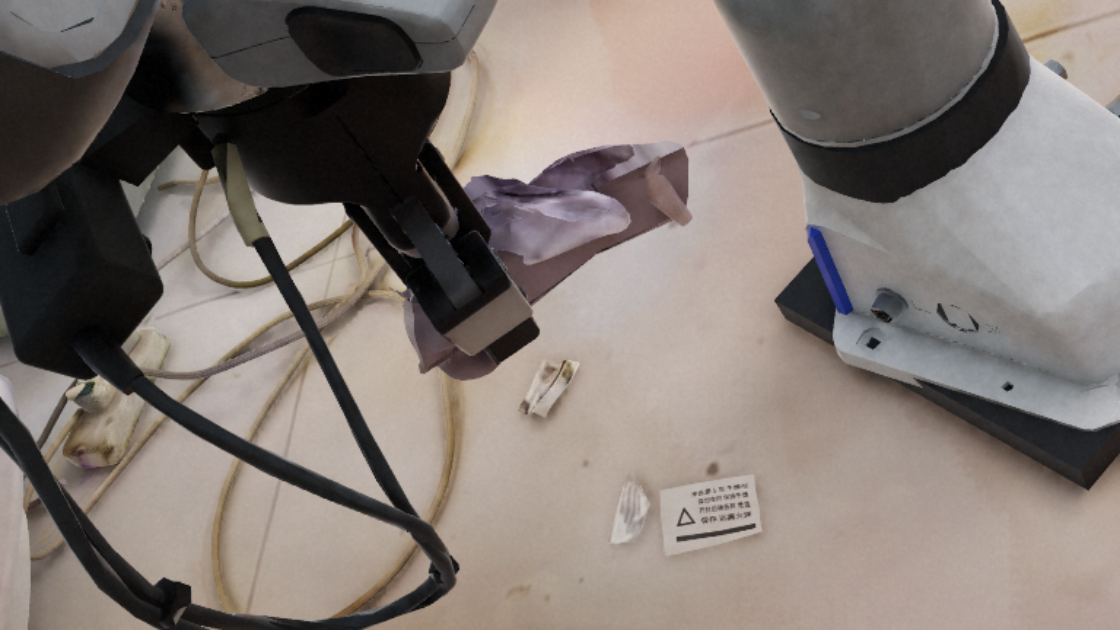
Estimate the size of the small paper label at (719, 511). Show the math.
True span ≈ 5.4 cm
Edges: (662, 523), (757, 504)
Span in the image = √((757 - 662)² + (523 - 504)²) = 97 px
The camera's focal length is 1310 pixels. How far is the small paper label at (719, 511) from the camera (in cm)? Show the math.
Distance from the camera = focal length · true span / span in the image = 1310 · 5.4 / 97 = 72.9 cm
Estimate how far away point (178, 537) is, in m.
0.90
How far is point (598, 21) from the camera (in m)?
1.02
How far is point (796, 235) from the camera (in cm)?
78.6
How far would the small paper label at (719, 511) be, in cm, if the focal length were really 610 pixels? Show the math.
Distance from the camera = focal length · true span / span in the image = 610 · 5.4 / 97 = 34.0 cm
